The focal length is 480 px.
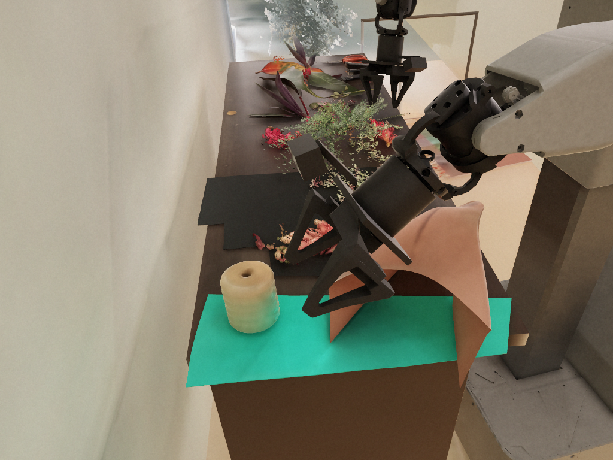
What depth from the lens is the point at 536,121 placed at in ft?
1.286

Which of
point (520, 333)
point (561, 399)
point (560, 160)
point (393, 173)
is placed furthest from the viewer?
point (561, 399)

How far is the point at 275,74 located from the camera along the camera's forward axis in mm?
1478

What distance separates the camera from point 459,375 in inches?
23.67

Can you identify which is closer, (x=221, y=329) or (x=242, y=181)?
(x=221, y=329)

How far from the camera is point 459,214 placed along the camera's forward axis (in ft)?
2.400

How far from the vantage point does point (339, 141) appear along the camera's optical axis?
3.739 feet

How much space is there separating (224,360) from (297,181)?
0.458 metres

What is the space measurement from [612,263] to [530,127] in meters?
0.846

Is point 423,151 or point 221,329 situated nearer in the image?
point 221,329

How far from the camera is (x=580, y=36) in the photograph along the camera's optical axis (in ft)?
1.347

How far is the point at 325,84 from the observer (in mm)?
1419

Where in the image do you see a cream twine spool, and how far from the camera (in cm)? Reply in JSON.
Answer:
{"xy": [254, 302], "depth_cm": 64.0}

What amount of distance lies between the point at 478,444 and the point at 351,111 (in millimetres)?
817

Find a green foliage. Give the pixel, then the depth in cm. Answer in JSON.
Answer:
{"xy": [351, 121], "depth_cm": 98.4}

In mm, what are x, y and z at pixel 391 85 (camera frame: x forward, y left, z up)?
(1132, -201, 341)

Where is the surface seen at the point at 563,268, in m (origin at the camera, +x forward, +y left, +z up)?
(0.930, -0.497, -0.075)

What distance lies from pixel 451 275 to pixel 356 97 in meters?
0.863

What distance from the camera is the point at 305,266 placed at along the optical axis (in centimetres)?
78.6
